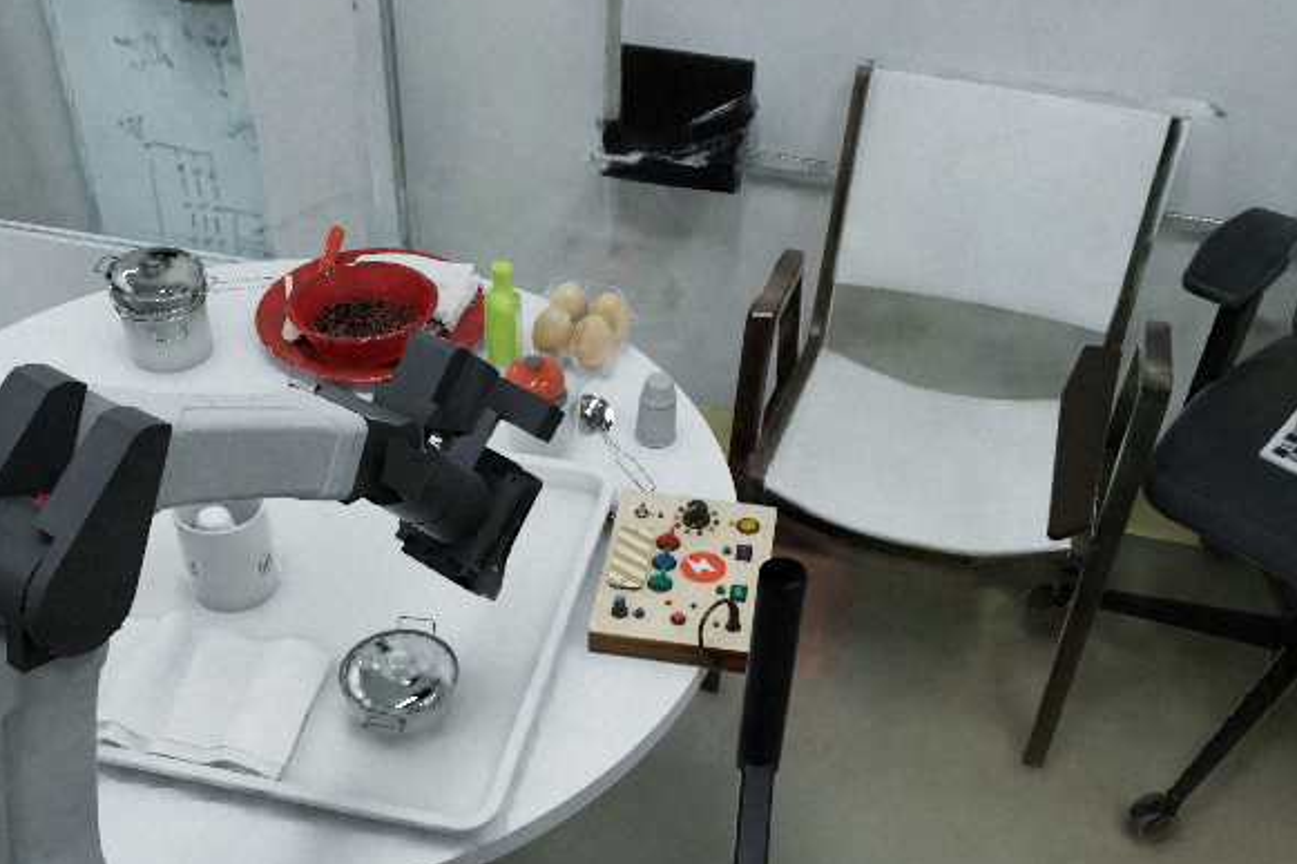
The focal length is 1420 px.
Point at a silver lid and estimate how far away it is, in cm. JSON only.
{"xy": [396, 666], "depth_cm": 116.3}
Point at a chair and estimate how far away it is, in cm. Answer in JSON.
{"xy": [873, 456], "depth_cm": 200.6}
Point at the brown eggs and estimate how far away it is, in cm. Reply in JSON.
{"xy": [594, 329], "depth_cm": 148.6}
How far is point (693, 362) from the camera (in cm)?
249.1
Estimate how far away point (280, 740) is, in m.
1.146
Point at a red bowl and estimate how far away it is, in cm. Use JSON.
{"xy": [360, 280], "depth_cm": 158.5}
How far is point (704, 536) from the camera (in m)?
1.322
